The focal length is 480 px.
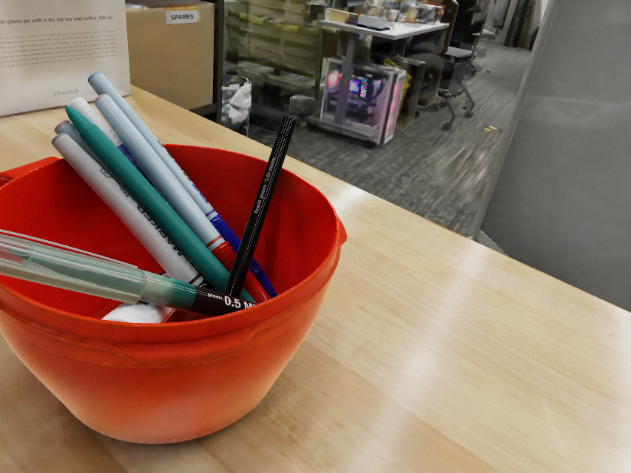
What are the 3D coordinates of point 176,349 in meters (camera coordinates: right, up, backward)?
(-0.041, -0.033, -0.142)

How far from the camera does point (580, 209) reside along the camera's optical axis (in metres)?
1.438

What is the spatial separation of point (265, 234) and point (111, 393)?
0.123m

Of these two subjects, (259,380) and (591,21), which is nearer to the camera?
(259,380)

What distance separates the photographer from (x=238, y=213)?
264 millimetres

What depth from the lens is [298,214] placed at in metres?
0.242

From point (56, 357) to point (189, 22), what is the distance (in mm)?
1212

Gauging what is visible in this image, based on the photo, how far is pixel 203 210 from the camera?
0.783 ft

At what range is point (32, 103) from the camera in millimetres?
475

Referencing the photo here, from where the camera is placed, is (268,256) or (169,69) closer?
(268,256)

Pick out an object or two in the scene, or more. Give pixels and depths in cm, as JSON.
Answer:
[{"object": "marker", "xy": [174, 187], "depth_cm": 22.7}, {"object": "black ball pen", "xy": [260, 208], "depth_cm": 22.6}, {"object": "green felt pen", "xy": [95, 139], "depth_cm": 21.4}]

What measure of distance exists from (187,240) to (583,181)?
4.866 ft

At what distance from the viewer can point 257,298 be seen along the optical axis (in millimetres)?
229

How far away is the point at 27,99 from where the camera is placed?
470 mm

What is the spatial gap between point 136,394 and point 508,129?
5.791ft

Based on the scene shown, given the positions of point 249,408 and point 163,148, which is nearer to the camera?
point 249,408

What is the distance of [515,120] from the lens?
5.460 feet

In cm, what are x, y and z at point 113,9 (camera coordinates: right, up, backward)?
(-20.9, 23.6, -50.3)
